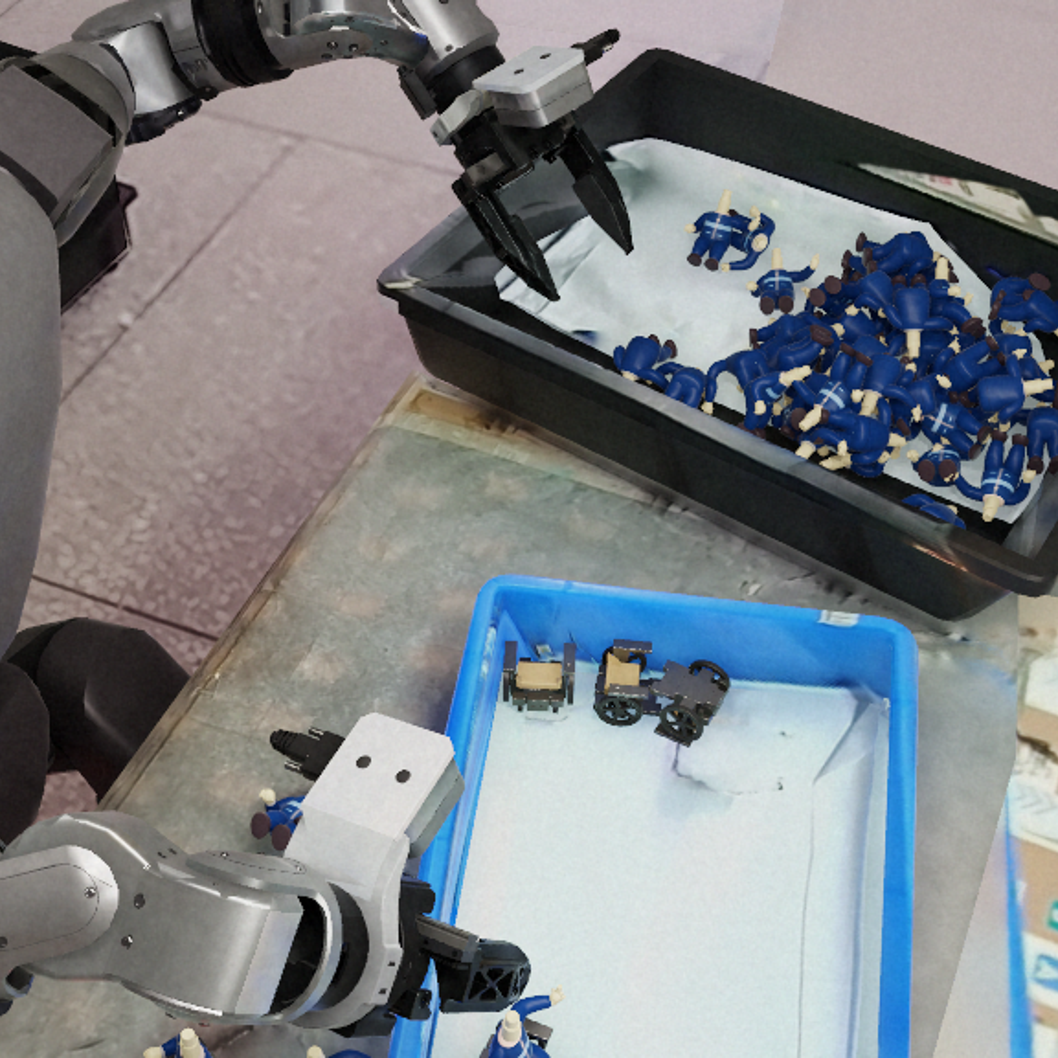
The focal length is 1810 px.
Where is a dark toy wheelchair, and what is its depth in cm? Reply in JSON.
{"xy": [698, 698], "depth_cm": 100.2}
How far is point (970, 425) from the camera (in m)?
1.15
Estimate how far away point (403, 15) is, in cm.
100.7
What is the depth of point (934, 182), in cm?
124.4
